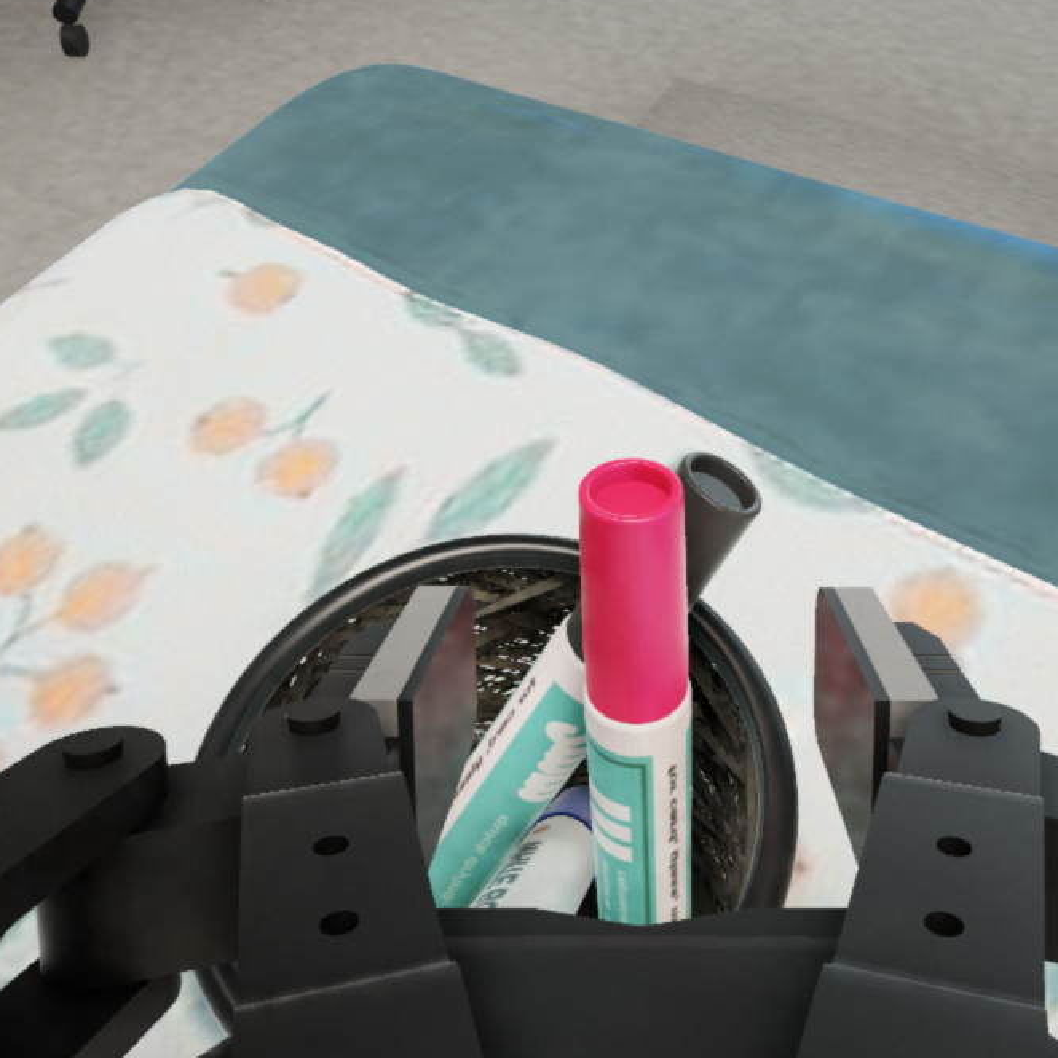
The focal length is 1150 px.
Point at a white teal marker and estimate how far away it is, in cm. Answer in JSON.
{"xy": [632, 836], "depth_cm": 17.8}
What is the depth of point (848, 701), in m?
0.131
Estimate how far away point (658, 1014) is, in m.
0.073
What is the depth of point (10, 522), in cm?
32.0
